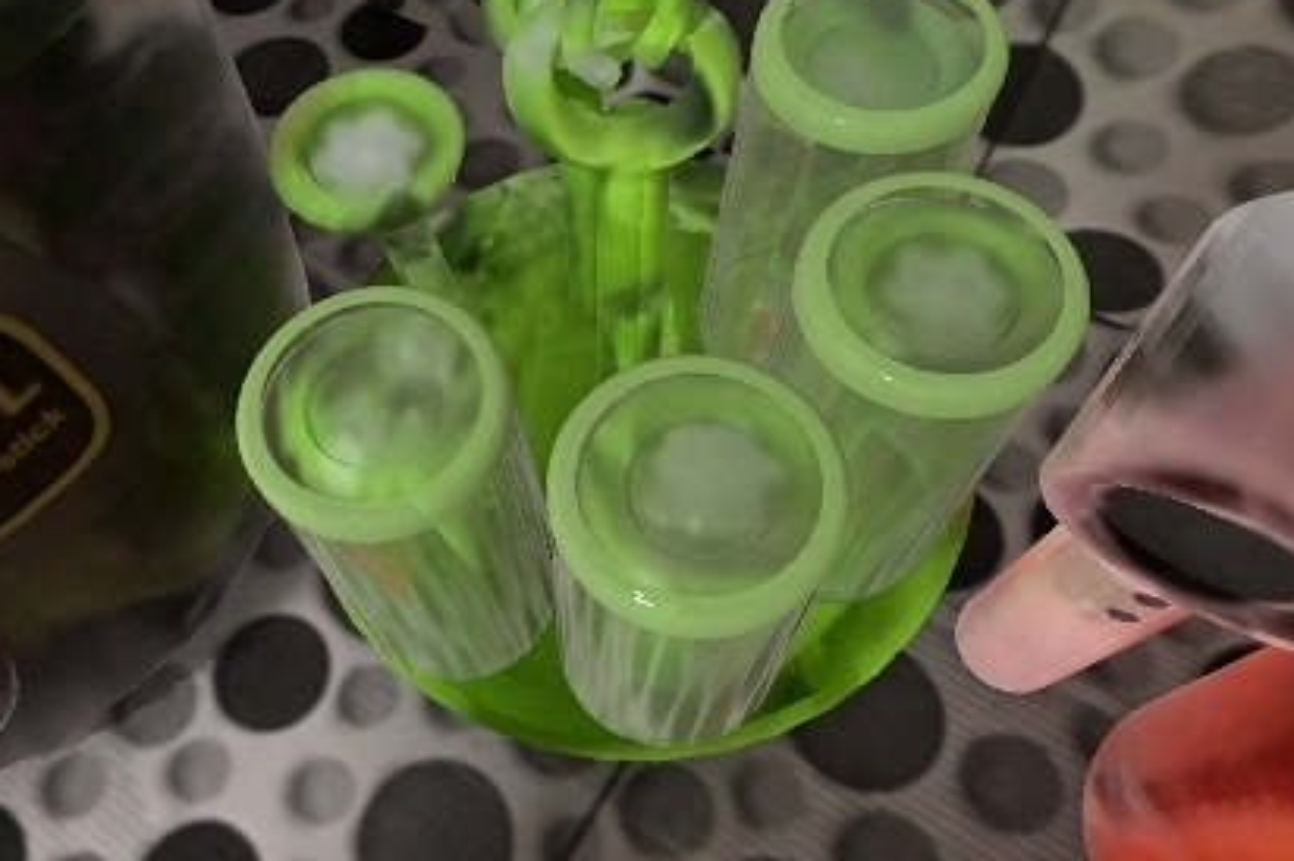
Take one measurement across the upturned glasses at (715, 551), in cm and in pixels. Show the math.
Actual size ≈ 4.8 cm
Endpoints: (553, 551), (837, 551)
Apparent size = 837 − 553 = 284 px
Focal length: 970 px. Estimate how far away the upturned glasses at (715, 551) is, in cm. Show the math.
Depth = focal length × actual size ÷ apparent size = 970 × 4.8 ÷ 284 = 16.4 cm
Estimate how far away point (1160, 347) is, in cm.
15.2
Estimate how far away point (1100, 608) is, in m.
0.20
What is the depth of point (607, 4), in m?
0.19
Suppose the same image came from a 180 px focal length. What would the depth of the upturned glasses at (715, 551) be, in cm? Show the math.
Depth = focal length × actual size ÷ apparent size = 180 × 4.8 ÷ 284 = 3.0 cm
